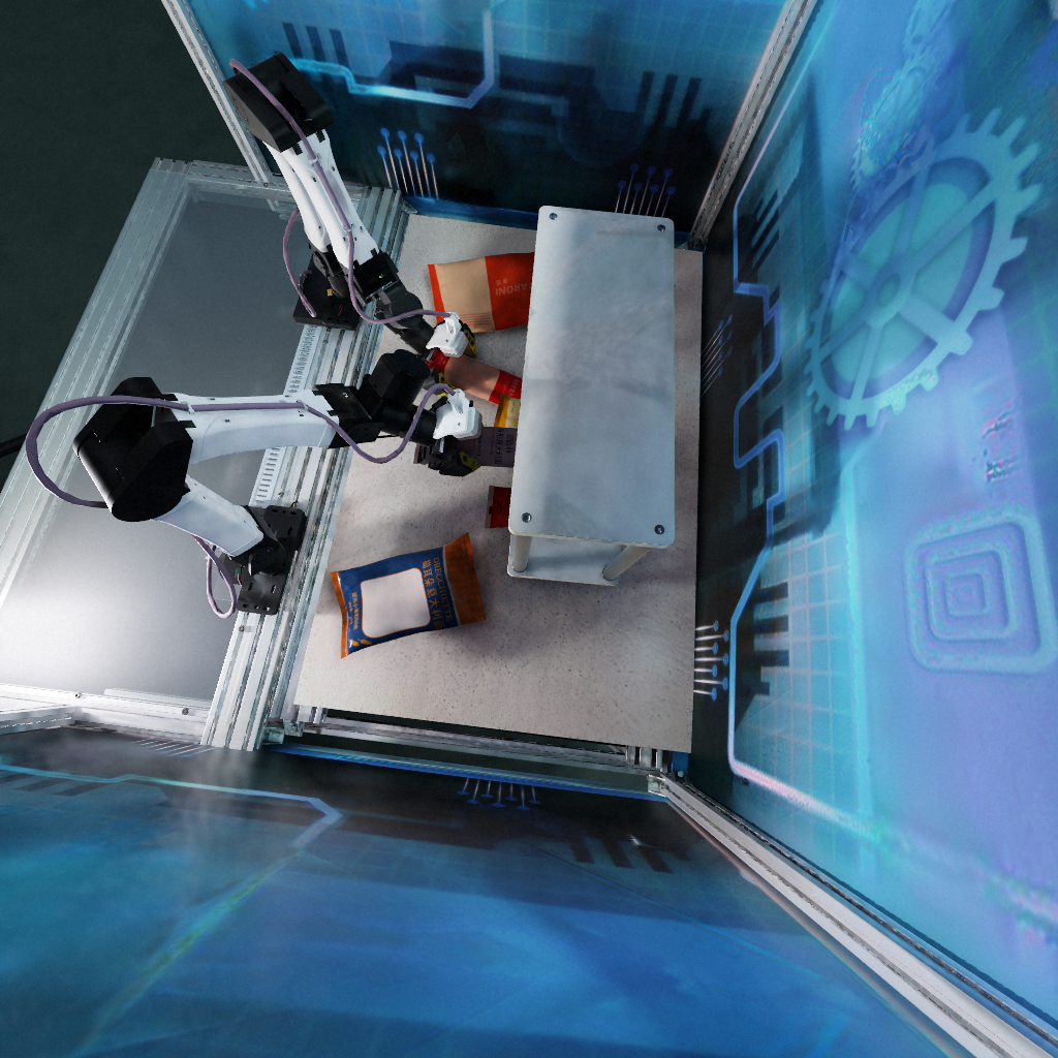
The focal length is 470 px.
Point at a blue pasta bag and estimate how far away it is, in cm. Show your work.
Pixel: (379, 609)
Opposite edges: (341, 612), (476, 576)
Size in the image = √((476 − 341)² + (612 − 576)²) = 140 px
Real size ≈ 24.5 cm
Distance = focal length × real size ÷ size in the image = 470 × 24.5 ÷ 140 = 82.2 cm
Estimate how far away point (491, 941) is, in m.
0.35
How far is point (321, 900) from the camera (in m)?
0.37
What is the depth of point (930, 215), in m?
0.46
